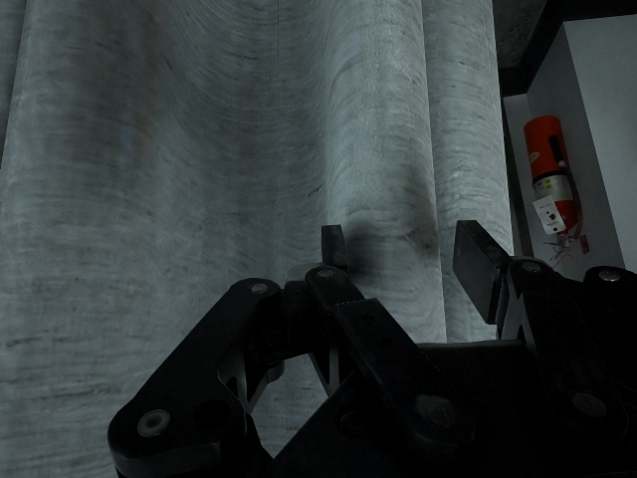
How much extra depth does the fire extinguisher at (555, 170) have over the surface at (53, 463)?
A: 14591 mm
B: 6718 mm
C: 1424 mm
D: 3094 mm
Answer: C
Estimate the camera's range to the surface at (152, 99).
A: 361 mm
B: 66 mm
C: 205 mm
D: 116 mm
Answer: C
Which of the surface at (587, 187) and the surface at (335, 469) is at the front, depth-wise?
A: the surface at (587, 187)
B: the surface at (335, 469)
Answer: B
So how far away from us is the surface at (452, 393) in this picture?
A: 123 mm
B: 78 mm
Answer: B
How far is the surface at (210, 148) from me, looking through this camera?
A: 260 mm
B: 449 mm
Answer: A
What's the spatial distance between the surface at (335, 469) and the surface at (53, 463)?
A: 111 mm
B: 208 mm
C: 731 mm
D: 390 mm
Answer: A
Would the surface at (618, 434) be more than 50 mm from the camera in this shot?
A: No
B: Yes
Answer: B
